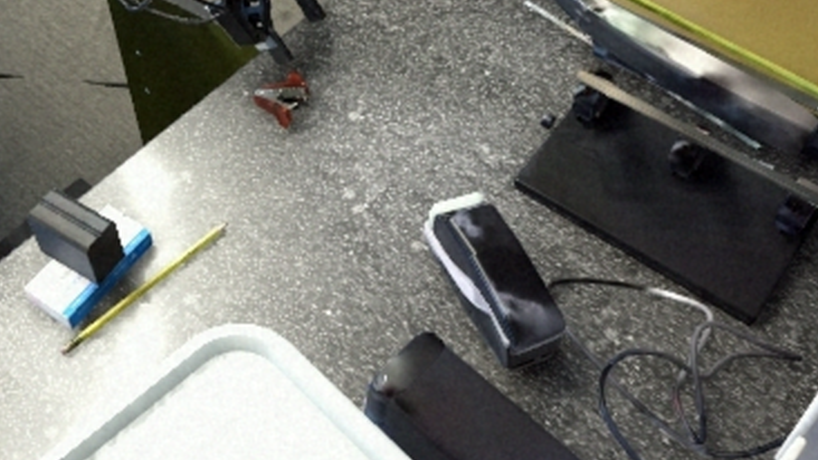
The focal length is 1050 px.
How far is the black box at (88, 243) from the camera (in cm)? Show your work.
Physical size ≈ 9.3 cm
Edges: (31, 209), (120, 262)
Apparent size = √((120 - 31)² + (262 - 209)²) = 104 px
Depth = focal length × physical size / apparent size = 1050 × 9.3 / 104 = 93.9 cm
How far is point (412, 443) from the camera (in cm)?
78.0
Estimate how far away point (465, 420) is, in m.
0.753
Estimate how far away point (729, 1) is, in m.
1.069
